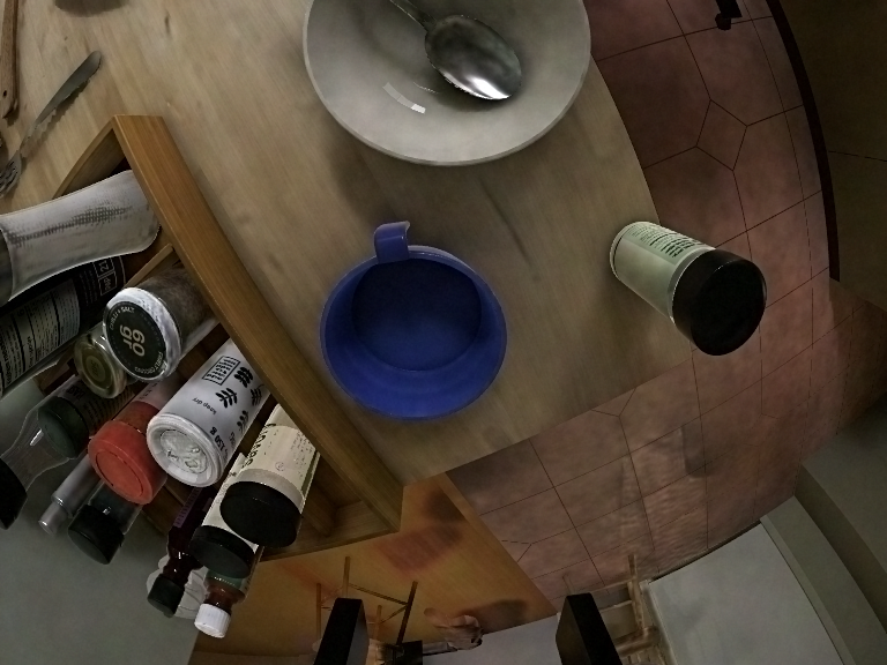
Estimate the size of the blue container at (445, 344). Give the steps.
True span: about 10.8 cm
Opposite edges: (340, 280), (487, 388)
Apparent span = sqrt((487 - 340)^2 + (388 - 280)^2) = 182 px
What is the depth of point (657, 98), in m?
0.971
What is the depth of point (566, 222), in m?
0.246
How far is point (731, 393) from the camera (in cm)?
143.4
